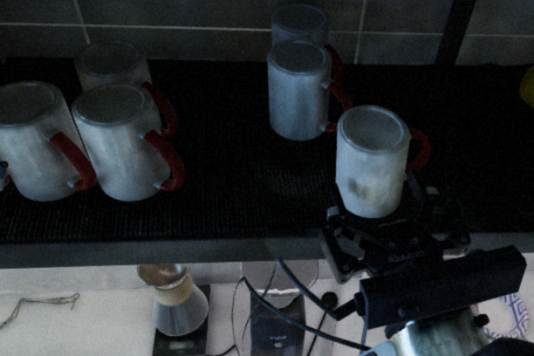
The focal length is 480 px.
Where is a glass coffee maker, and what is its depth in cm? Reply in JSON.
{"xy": [186, 308], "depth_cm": 105.2}
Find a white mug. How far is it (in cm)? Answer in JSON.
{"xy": [307, 83], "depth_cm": 57.2}
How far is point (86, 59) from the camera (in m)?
0.551
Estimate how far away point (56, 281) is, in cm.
114.1
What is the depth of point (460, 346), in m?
0.389
